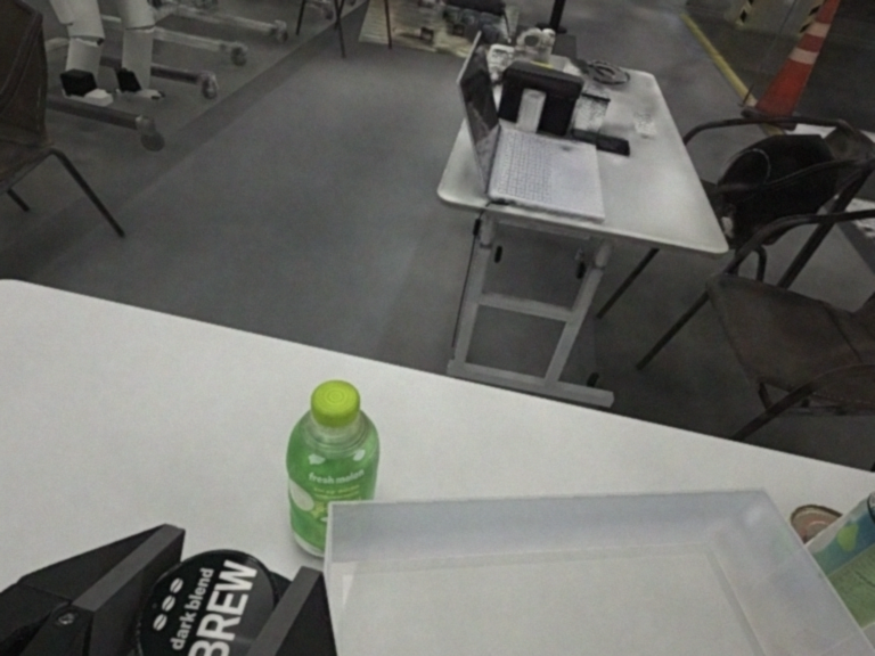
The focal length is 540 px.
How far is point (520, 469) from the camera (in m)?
0.495
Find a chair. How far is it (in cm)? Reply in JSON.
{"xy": [774, 347], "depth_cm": 128.3}
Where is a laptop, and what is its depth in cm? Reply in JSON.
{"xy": [542, 182], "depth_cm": 115.3}
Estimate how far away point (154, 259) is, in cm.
186.4
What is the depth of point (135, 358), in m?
0.531
